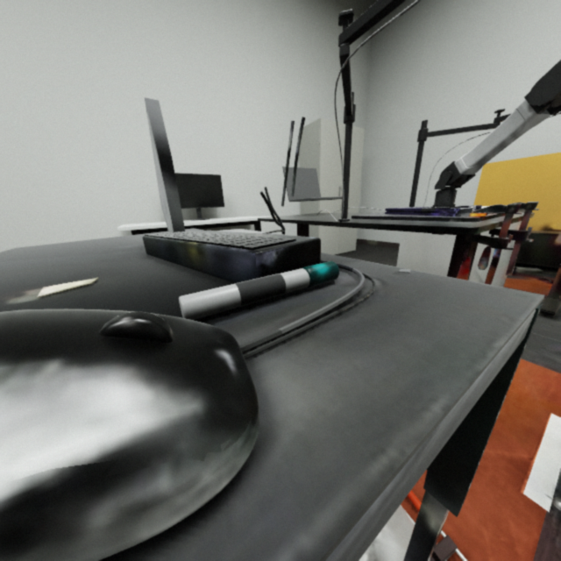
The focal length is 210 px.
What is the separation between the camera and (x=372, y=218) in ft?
2.90

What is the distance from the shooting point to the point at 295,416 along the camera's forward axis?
0.217 feet

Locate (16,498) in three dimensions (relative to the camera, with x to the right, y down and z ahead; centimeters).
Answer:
(-3.8, 3.2, 3.0)

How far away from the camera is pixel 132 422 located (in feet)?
0.13

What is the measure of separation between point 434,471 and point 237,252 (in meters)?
0.30

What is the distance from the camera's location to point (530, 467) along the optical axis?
653mm

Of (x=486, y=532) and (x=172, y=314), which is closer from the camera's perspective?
(x=172, y=314)

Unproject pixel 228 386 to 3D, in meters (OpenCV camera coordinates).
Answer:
(-0.014, 0.029, 0.056)

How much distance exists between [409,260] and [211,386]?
6.540ft

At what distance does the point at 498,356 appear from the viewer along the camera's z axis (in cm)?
9.6

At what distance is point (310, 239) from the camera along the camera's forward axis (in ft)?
0.65

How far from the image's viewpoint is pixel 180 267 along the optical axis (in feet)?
0.84

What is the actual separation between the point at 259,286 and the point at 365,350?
0.250 ft

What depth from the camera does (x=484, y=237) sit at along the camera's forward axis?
2.082ft

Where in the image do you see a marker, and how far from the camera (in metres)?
(258, 288), 0.140 metres

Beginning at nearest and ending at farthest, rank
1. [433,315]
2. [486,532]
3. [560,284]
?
[433,315] < [486,532] < [560,284]

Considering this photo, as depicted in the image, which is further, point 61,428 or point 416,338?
point 416,338

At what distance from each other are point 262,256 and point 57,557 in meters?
0.14
